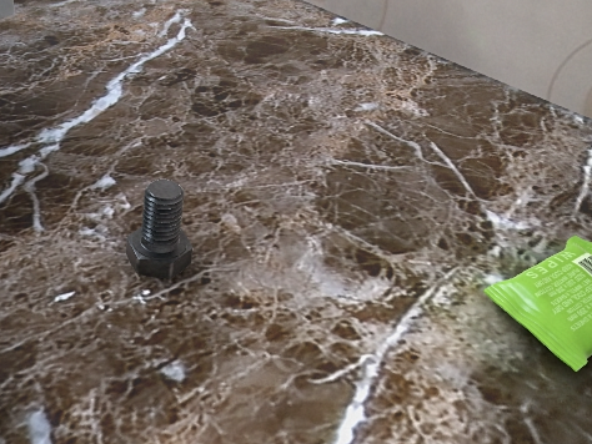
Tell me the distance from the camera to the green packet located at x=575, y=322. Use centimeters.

31.4 centimeters.

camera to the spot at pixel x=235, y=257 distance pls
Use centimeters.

32.9 centimeters.

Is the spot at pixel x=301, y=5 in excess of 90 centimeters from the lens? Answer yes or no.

No.

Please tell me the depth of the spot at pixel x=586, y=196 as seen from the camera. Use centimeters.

40.7 centimeters.

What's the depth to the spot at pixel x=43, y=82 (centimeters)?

40.5 centimeters.

